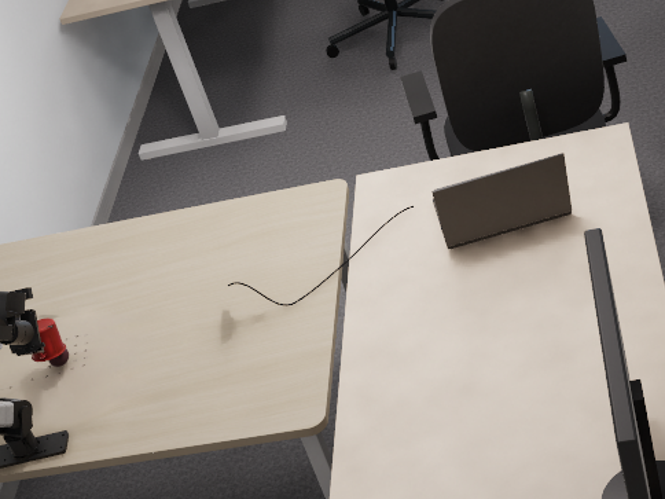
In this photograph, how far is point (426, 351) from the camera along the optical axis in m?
2.92

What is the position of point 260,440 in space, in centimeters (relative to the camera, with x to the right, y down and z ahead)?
(-16.0, 42.5, 285.7)

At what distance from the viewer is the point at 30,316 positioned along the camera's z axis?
3030 millimetres

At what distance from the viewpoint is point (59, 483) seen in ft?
13.21

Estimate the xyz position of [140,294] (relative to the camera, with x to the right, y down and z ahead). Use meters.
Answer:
(-0.508, 0.120, 3.399)

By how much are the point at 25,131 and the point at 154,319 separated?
157.9cm

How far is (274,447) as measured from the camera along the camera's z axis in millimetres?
3887

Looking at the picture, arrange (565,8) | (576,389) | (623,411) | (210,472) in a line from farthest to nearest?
1. (210,472)
2. (565,8)
3. (576,389)
4. (623,411)

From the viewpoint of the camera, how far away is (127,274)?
349.3cm

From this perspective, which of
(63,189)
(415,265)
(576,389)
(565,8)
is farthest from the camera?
(63,189)

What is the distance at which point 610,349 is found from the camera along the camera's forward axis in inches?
82.61

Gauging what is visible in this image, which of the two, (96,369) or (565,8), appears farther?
(565,8)

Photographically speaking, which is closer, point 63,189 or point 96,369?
point 96,369

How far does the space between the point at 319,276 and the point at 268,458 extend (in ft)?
2.76

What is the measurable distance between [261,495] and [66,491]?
0.67 metres

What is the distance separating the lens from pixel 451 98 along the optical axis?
3.63 meters

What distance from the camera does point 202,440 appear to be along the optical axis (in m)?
2.89

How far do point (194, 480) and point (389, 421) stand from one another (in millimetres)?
1265

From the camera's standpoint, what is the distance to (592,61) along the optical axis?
3.62 metres

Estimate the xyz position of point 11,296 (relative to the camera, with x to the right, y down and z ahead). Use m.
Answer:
(-0.731, 0.106, 2.925)

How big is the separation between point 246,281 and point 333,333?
362mm

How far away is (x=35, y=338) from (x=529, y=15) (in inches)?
61.56

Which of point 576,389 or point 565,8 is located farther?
point 565,8
